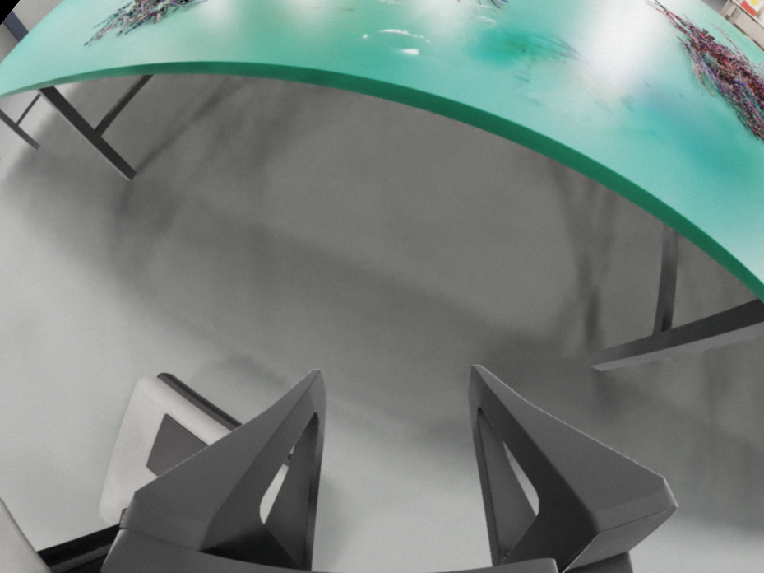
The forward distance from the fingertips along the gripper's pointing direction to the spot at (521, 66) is 21.8 cm.
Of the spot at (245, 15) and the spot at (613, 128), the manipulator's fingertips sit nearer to the spot at (613, 128).
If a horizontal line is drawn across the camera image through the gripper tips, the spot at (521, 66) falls above it.
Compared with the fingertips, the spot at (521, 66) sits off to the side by 11.2 cm to the right.
